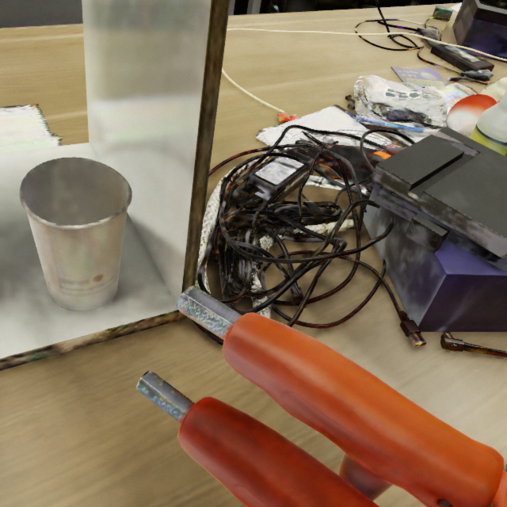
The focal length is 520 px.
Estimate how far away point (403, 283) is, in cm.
54.2
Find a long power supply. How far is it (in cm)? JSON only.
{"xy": [459, 57], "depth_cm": 114.7}
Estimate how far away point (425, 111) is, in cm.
87.3
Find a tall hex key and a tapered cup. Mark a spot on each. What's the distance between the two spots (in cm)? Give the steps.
Tall hex key: pixel (253, 480), depth ≈ 15.8 cm
Tapered cup: pixel (81, 237), depth ≈ 38.1 cm
Gap across the image ≈ 15.1 cm
Depth gap = 38.1 − 15.8 = 22.3 cm
Straight-line distance = √(gap across the image² + depth gap²) = √(15.1² + 22.3²) = 26.9 cm
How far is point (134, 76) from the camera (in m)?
0.442
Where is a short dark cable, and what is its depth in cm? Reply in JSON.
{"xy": [452, 347], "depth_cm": 50.1}
